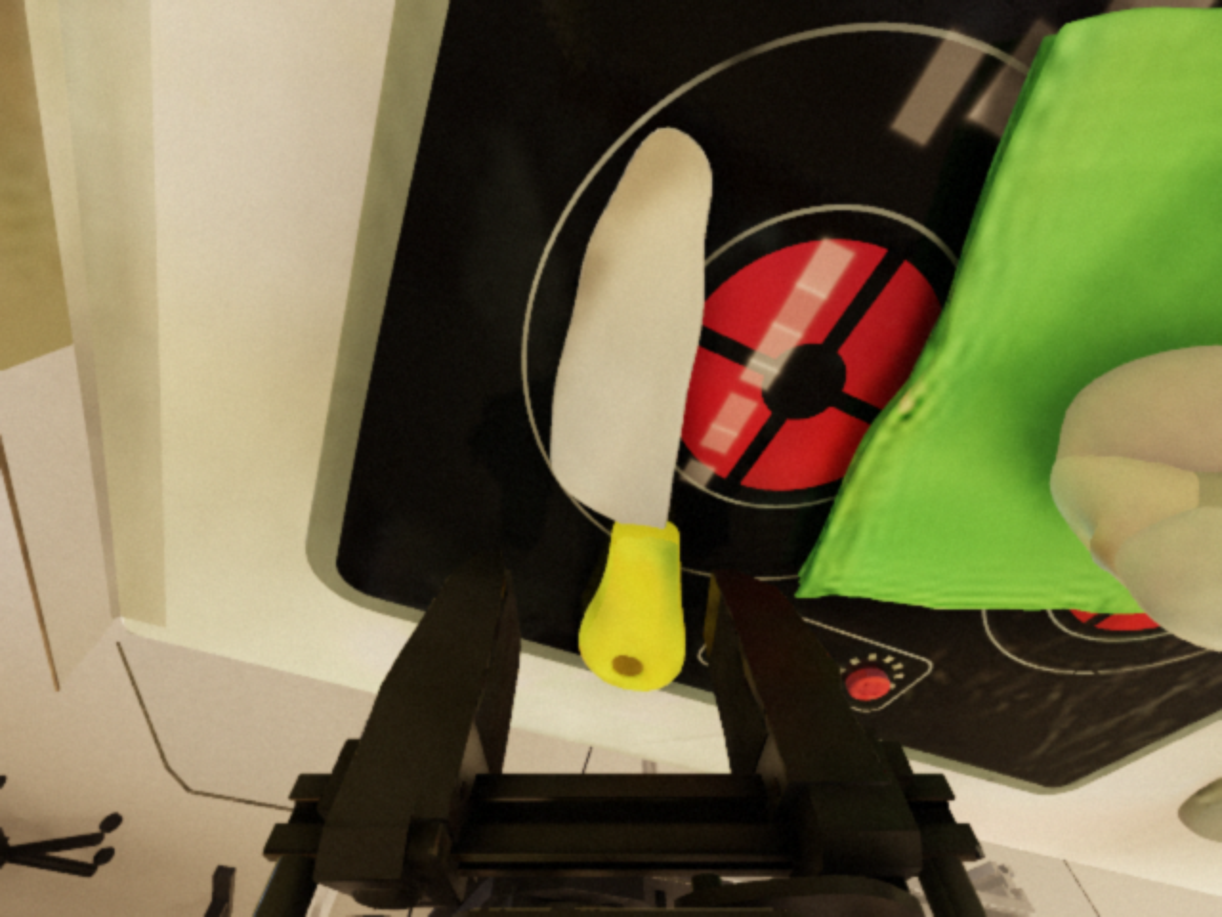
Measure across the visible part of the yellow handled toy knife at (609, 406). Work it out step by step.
Real size: about 2.6 cm
Endpoints: (551, 403), (683, 411)
Apparent size = sqrt((683 - 551)^2 + (411 - 403)^2) = 132 px
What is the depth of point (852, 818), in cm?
6.2
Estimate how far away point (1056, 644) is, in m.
0.138
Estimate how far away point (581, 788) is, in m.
0.074
